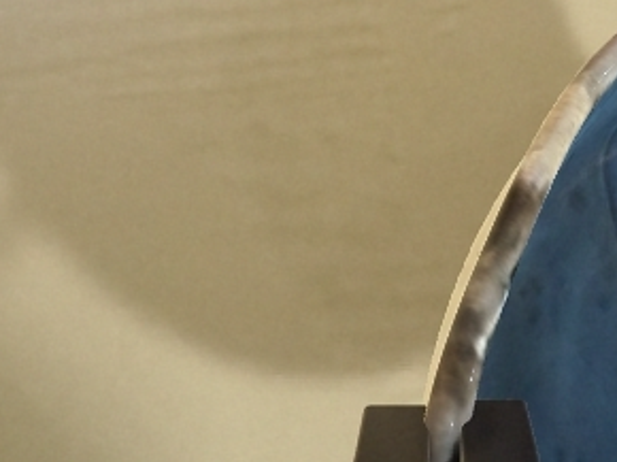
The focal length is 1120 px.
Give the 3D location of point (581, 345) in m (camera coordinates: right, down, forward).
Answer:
(0.045, 0.019, 0.184)

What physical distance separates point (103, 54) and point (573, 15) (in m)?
0.17

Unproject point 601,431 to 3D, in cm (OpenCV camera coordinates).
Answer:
(4.8, 3.3, 18.4)

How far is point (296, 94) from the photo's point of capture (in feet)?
1.12

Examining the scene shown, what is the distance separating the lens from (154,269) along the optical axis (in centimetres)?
32.3

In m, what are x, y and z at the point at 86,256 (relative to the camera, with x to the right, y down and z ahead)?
(-0.059, 0.007, 0.316)

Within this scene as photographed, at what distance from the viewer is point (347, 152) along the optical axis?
1.142ft

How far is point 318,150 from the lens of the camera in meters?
0.34

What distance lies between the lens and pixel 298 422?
0.34 metres

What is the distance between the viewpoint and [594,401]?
18.4 centimetres

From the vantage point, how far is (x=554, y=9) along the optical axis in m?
0.38

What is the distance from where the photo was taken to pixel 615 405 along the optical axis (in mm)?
187

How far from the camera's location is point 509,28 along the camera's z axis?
1.229 ft
